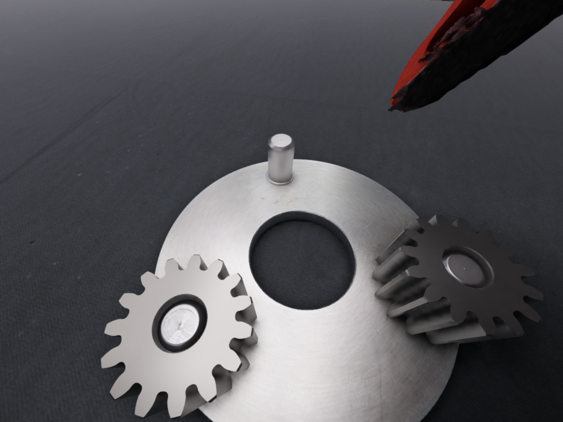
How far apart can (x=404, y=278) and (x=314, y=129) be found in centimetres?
14.0

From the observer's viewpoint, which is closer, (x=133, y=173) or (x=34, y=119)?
(x=133, y=173)

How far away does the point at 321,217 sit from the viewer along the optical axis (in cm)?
11.7

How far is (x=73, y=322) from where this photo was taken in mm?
86

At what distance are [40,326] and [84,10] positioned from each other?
0.552 metres

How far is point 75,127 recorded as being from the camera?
0.558 feet

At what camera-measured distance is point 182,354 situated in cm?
5.4

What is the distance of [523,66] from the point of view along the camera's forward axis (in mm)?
268

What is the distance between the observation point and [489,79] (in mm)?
245

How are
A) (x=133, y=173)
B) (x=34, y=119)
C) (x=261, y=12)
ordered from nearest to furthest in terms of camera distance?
(x=133, y=173), (x=34, y=119), (x=261, y=12)

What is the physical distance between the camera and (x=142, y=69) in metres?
0.239

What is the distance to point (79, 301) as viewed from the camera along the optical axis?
0.300ft

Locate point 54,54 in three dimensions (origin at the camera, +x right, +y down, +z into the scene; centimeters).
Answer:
(-27.9, -19.0, 25.7)

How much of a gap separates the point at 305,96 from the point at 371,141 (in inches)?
3.29

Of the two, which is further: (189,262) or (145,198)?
(145,198)

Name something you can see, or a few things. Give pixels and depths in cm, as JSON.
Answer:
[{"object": "planetary gear", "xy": [476, 310], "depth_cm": 6.5}]

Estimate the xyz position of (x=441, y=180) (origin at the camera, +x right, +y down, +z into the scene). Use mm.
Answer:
(105, -19, 149)

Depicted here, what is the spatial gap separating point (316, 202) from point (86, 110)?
221 mm
